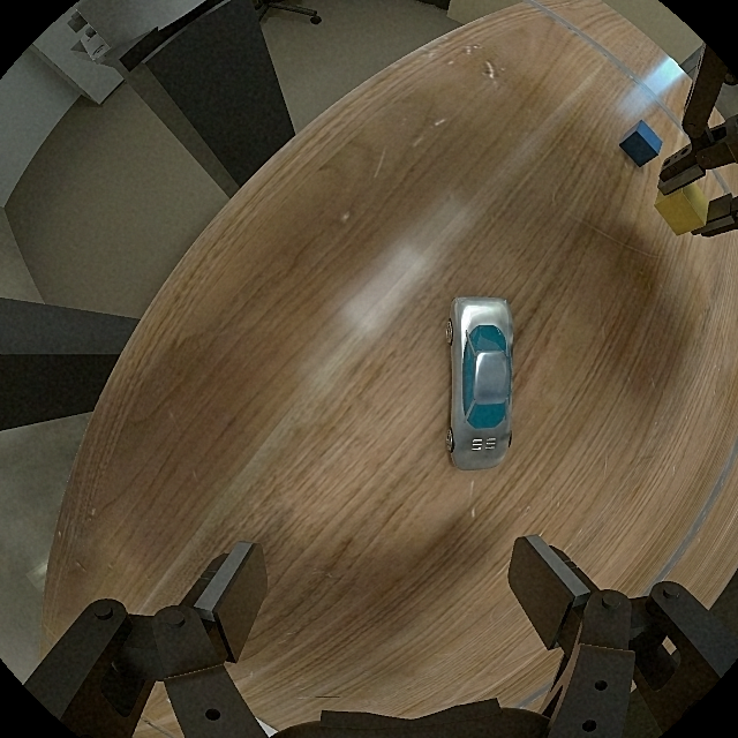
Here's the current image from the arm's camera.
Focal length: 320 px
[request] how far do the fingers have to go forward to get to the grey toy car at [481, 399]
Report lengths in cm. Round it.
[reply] 5 cm.
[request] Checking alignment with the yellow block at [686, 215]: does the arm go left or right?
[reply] Right.
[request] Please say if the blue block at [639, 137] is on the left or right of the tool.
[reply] Right.
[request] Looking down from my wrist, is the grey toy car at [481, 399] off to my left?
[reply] Nope.
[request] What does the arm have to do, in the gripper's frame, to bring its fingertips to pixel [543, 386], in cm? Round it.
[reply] Right: 9 cm; up: 5 cm; forward: 7 cm.
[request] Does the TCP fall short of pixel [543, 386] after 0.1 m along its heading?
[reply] Nope.
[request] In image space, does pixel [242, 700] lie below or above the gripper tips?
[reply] Below.
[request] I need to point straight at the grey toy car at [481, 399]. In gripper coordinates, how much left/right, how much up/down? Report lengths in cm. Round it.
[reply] Right: 4 cm; up: 5 cm.
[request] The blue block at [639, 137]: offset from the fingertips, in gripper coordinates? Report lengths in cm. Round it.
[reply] Right: 19 cm; up: 24 cm; forward: 5 cm.
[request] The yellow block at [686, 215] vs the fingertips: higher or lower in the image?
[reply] Higher.
